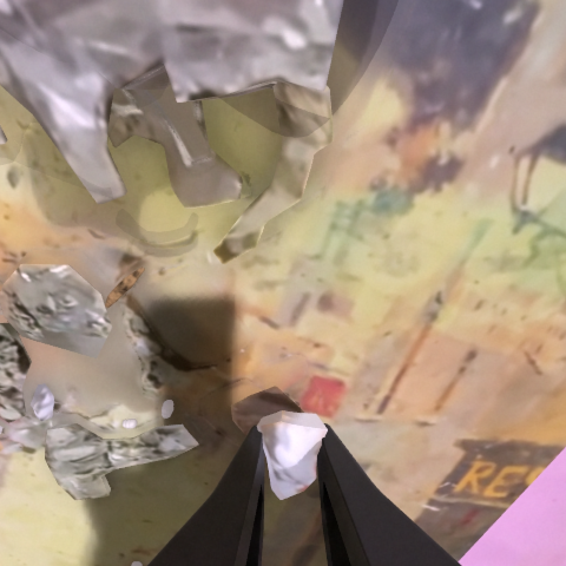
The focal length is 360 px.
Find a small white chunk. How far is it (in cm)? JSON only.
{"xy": [291, 476], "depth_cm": 9.7}
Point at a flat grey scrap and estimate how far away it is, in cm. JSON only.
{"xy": [47, 303], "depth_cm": 11.6}
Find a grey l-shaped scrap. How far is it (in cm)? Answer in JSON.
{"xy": [74, 466], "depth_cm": 14.2}
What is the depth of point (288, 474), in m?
0.096
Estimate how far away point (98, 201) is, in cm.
7.2
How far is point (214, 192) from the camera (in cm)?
10.2
